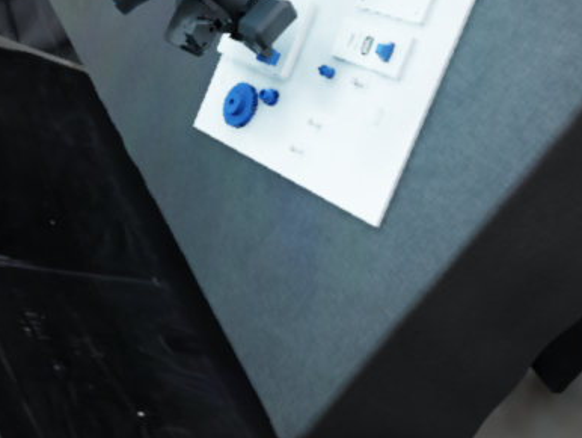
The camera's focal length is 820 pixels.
which farther the spot at pixel <487, 162> vs the large blue gear at <235, 115>: the large blue gear at <235, 115>
the spot at pixel <400, 111> depth estimate: 91.5 cm
distance between the spot at pixel <343, 407> and the large blue gear at <235, 115>: 40.6 cm
the spot at pixel <526, 366> camera range: 107.4 cm
distance from the spot at pixel <526, 366> to the spot at pixel <487, 162>: 36.2 cm
lens-to-spot at pixel <168, 191> distance: 120.1 cm
distance between the spot at pixel <400, 111> and the spot at pixel <168, 191>: 42.3 cm
the spot at pixel <343, 407> depth (from camera): 93.1 cm
